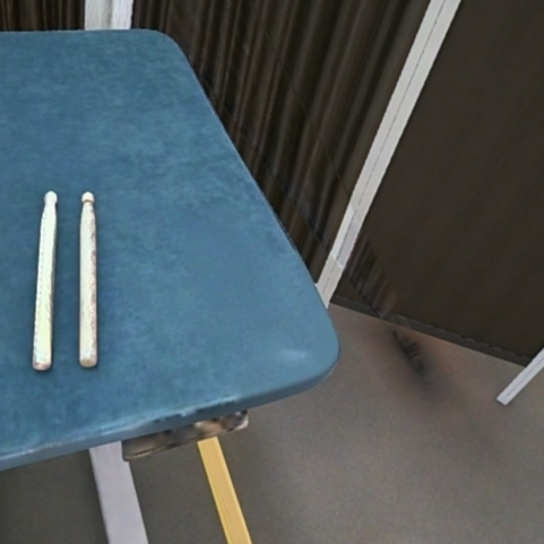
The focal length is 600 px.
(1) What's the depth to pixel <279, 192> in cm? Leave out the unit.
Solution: 129.3
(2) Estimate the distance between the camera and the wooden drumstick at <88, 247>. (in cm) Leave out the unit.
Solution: 63.2
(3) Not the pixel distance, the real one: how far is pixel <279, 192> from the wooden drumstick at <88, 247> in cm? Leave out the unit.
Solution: 71.0
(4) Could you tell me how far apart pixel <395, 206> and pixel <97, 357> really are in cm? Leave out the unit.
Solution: 83.1
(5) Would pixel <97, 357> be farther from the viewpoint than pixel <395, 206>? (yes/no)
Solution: No
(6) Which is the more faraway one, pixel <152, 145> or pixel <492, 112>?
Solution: pixel <492, 112>
